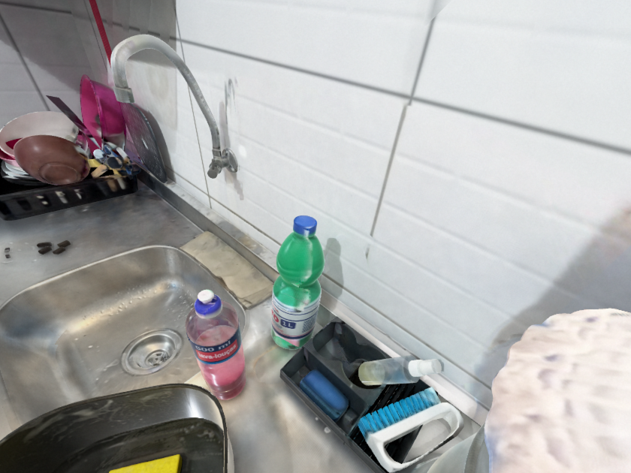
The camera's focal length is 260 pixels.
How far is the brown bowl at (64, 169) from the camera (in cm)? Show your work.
Physical span: about 12.6 cm
Opposite edges: (51, 135), (51, 183)
Span in pixels = 183 - 135 = 48 px
Distance = focal length * physical span / span in pixels = 260 * 12.6 / 48 = 68.2 cm
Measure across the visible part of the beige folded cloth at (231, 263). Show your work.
Physical span: about 8.3 cm
Opposite edges: (219, 277), (240, 254)
Span in pixels = sqrt((240 - 219)^2 + (277 - 254)^2) = 31 px
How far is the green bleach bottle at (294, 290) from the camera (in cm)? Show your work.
Physical span: about 8.5 cm
Opposite edges: (272, 288), (321, 294)
Span in pixels = sqrt((321 - 272)^2 + (294 - 288)^2) = 49 px
Distance = focal length * physical span / span in pixels = 260 * 8.5 / 49 = 45.1 cm
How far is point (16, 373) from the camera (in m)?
0.451
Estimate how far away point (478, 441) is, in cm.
21.5
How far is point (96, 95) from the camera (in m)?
0.764
